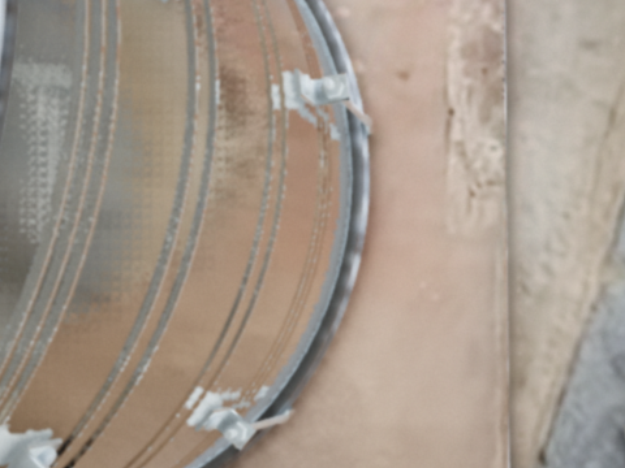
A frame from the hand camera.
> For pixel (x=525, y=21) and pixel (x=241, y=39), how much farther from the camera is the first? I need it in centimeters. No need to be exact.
approximately 21 centimeters
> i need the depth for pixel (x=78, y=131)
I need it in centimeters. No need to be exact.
approximately 33 centimeters
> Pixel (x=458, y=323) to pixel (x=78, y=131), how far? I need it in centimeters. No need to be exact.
approximately 39 centimeters
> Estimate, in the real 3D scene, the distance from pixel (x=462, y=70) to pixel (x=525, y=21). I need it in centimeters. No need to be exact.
approximately 5 centimeters
